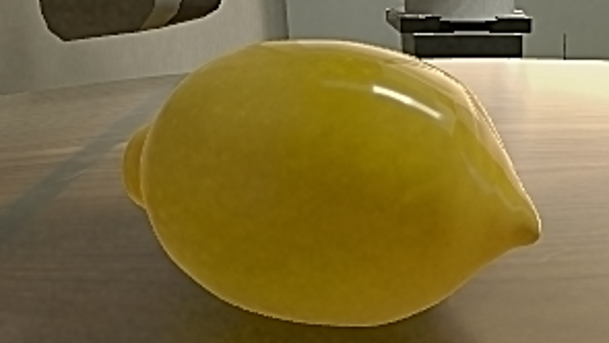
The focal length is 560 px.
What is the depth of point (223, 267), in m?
0.097
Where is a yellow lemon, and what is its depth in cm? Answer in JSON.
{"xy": [329, 143], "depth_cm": 8.5}
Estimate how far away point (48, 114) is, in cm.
35.6
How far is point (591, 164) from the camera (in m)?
0.200
